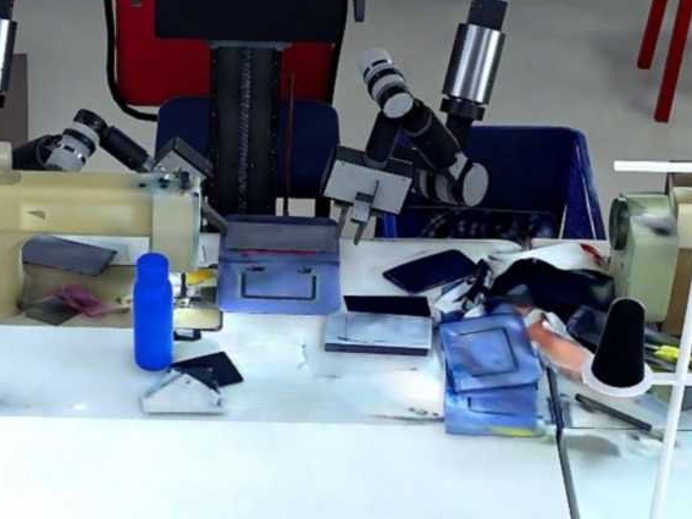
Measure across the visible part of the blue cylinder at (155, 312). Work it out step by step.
True size ~ 6.2 cm
Opposite edges: (133, 312), (173, 312)
Size in pixels = 173 - 133 = 40 px
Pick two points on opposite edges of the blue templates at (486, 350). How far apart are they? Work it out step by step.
True size ~ 14.3 cm
Opposite edges: (445, 356), (533, 345)
Size in pixels = sqrt((533 - 445)**2 + (356 - 345)**2) = 89 px
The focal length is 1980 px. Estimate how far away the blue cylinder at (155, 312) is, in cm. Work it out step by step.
Depth = focal length * true size / size in pixels = 1980 * 6.2 / 40 = 306.9 cm
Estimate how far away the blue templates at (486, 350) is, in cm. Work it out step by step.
Depth = focal length * true size / size in pixels = 1980 * 14.3 / 89 = 318.1 cm
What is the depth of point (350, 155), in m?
3.243
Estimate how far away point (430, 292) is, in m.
3.313
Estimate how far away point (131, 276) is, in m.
3.313
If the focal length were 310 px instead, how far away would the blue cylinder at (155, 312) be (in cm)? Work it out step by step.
Depth = focal length * true size / size in pixels = 310 * 6.2 / 40 = 48.0 cm
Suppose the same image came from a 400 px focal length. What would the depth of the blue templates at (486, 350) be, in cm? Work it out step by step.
Depth = focal length * true size / size in pixels = 400 * 14.3 / 89 = 64.3 cm
